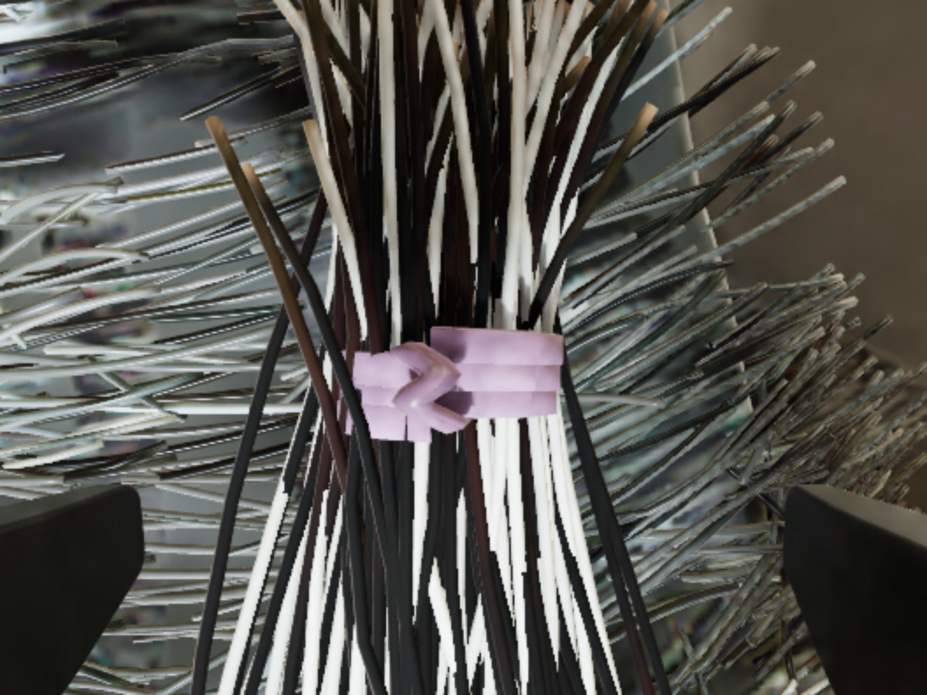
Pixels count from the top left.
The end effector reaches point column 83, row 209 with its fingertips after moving 0.076 m left, 0.038 m up and 0.054 m forward.
